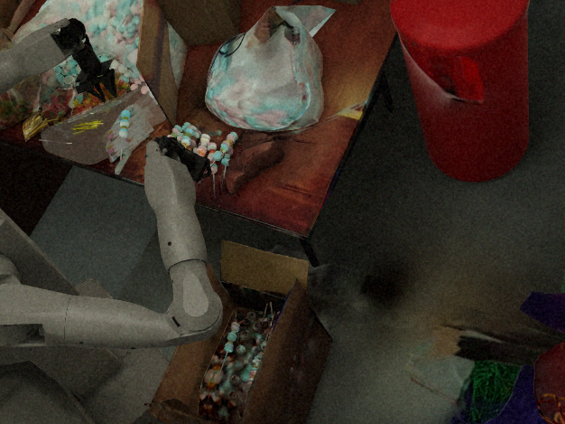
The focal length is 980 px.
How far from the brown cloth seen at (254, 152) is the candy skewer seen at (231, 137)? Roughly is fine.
The 3D distance between the candy skewer seen at (231, 137) and the brown cloth seen at (254, 152) comes to 0.1 m.
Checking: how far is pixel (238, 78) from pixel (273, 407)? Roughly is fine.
As the crow flies, pixel (238, 78) to pixel (273, 407) is 0.9 m.
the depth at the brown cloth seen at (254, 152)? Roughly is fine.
Relative to the camera, the brown cloth seen at (254, 152) sits at a depth of 2.6 m.
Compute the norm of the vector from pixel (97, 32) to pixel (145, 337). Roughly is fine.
Measured in 3D, the distance from pixel (97, 32) to pixel (145, 337) is 1.2 m.
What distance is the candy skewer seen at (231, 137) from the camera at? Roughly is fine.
The camera sees the candy skewer seen at (231, 137) at a depth of 2.7 m.
